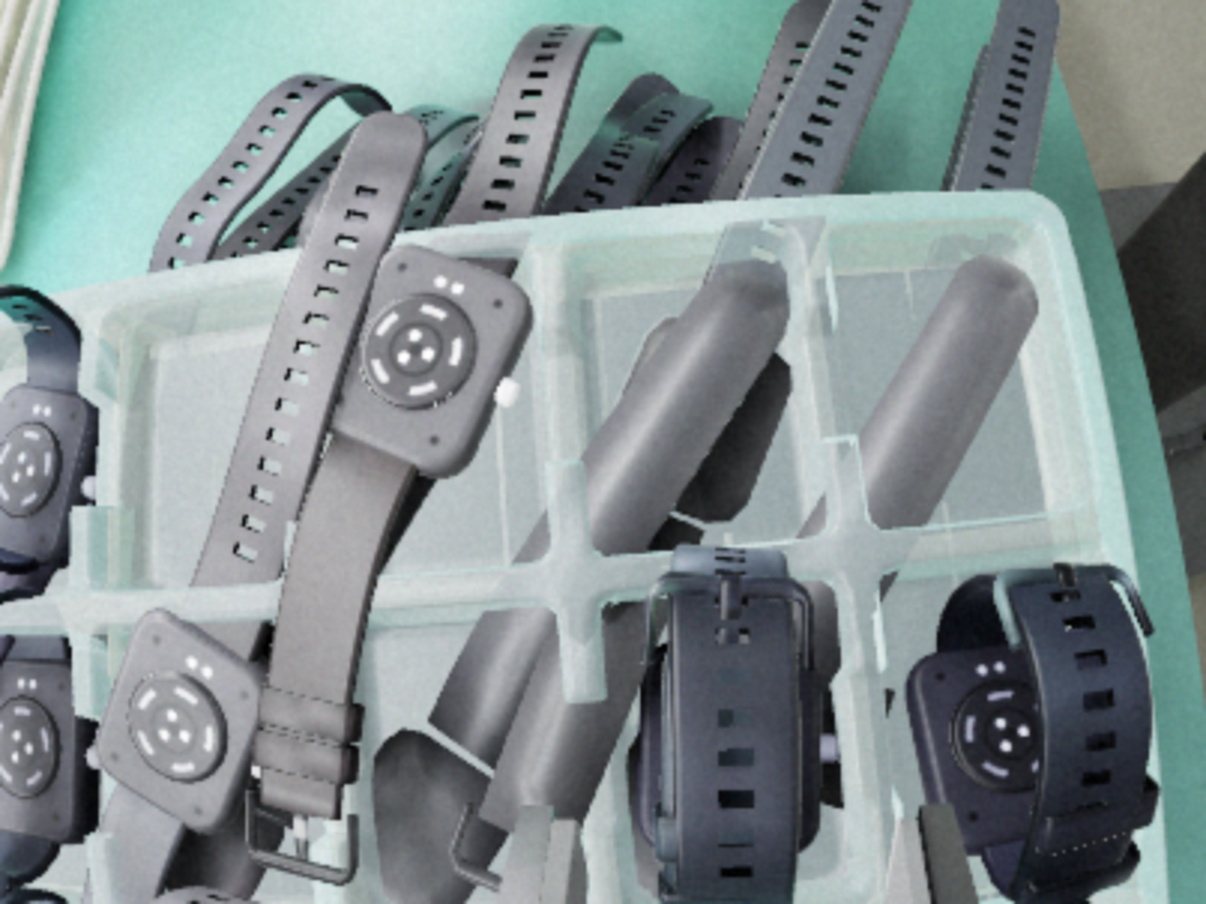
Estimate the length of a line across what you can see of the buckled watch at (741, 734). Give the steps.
True size: about 3.7 cm
Endpoints: (637, 734), (819, 734)
Apparent size = 819 - 637 = 182 px
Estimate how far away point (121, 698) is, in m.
0.172
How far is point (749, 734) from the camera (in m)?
0.141
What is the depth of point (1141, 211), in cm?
107.8
